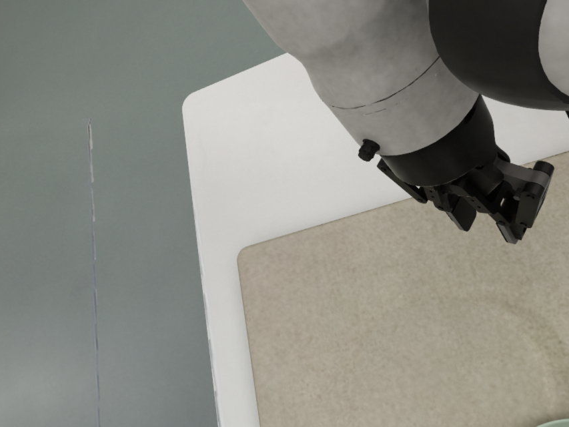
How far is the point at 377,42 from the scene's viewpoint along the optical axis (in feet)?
0.729

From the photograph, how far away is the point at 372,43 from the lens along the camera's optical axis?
0.222 metres

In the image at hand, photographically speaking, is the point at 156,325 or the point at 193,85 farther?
the point at 193,85

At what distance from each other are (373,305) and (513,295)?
0.559ft

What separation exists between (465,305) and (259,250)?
29.8cm

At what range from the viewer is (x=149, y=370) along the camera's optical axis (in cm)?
164.6

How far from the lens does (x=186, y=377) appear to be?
1.584 metres

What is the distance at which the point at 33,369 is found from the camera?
184.5cm

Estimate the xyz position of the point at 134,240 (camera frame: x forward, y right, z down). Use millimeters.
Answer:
(1835, -572, 103)

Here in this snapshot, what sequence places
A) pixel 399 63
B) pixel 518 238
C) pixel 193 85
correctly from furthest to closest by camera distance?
1. pixel 193 85
2. pixel 518 238
3. pixel 399 63

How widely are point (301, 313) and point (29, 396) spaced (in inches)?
63.56

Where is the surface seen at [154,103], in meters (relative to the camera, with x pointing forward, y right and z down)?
(2.004, -0.542, -0.461)

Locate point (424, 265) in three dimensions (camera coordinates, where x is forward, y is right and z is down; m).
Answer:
(0.606, 0.181, 0.068)

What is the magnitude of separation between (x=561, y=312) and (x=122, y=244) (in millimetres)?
1622

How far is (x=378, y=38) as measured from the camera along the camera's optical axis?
8.68 inches

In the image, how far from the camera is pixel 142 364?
1664mm

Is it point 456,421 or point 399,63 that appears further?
point 456,421

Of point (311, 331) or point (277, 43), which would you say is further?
point (311, 331)

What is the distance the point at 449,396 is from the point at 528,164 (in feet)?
1.011

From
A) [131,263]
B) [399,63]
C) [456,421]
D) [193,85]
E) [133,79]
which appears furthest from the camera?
[133,79]

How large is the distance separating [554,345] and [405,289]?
177 mm

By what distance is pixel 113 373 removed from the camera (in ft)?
5.575

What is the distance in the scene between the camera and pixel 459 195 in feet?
1.112
